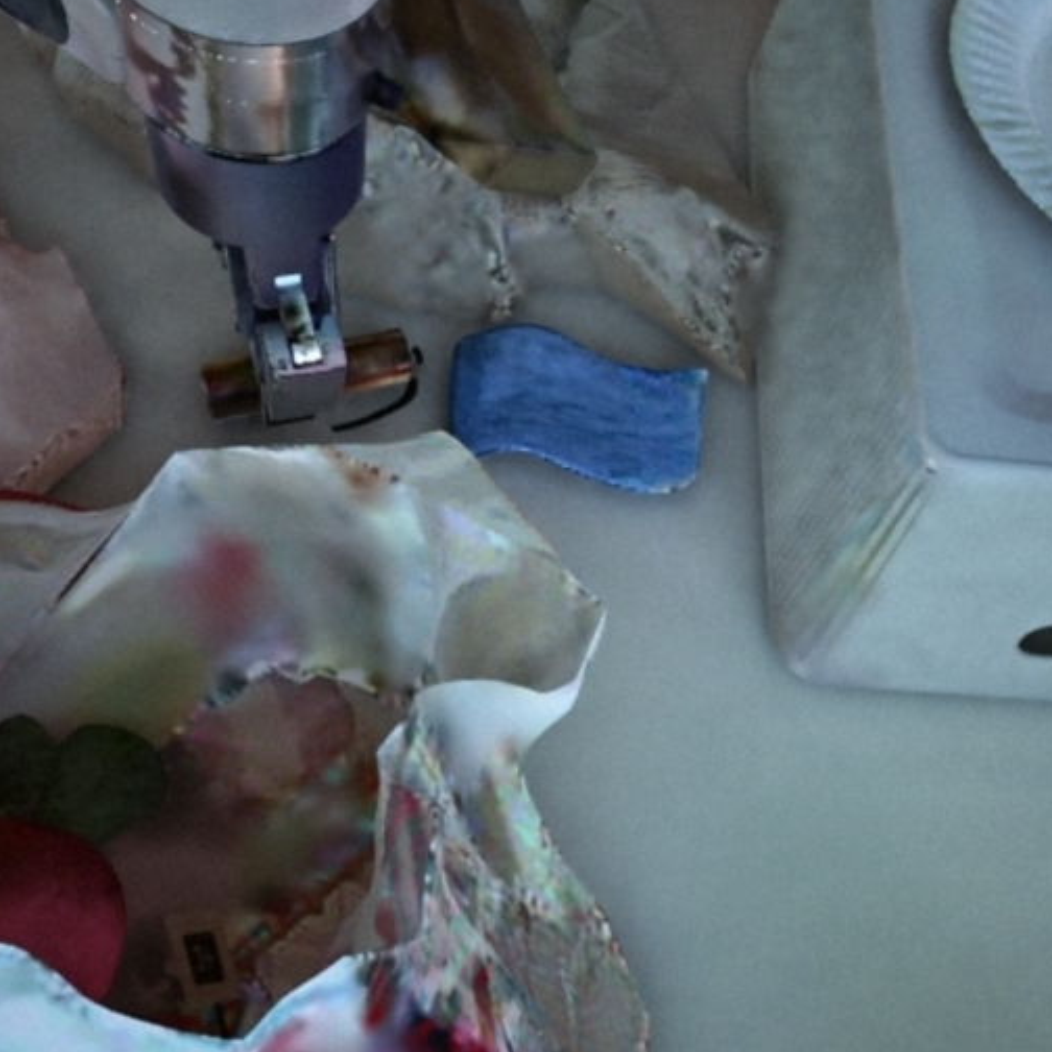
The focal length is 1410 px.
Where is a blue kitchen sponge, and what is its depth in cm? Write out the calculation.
Location: (524, 366)
Edges: (451, 379), (701, 433)
Apparent size = sqrt((701 - 451)^2 + (433 - 379)^2) = 256 px
True size ≈ 11.6 cm
Depth = focal length * true size / apparent size = 1410 * 11.6 / 256 = 63.9 cm
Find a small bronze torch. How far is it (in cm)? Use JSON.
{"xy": [391, 355], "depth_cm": 62.6}
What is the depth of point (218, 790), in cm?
54.9
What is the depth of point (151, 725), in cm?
55.6
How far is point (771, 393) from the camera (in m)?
0.66
